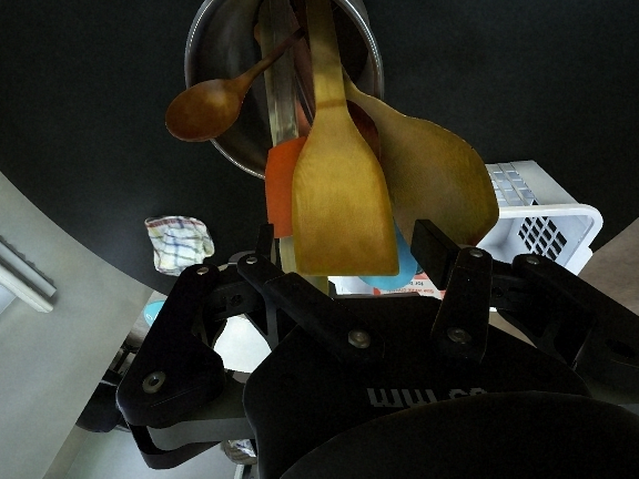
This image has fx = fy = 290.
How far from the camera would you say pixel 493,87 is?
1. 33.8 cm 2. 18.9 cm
1. 33.8 cm
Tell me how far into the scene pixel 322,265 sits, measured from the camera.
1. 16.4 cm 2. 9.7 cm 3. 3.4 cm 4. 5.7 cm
1. 16.4 cm
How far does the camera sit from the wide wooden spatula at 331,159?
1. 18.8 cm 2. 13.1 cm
1. 18.8 cm
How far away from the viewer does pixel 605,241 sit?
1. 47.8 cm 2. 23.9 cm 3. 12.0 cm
1. 47.8 cm
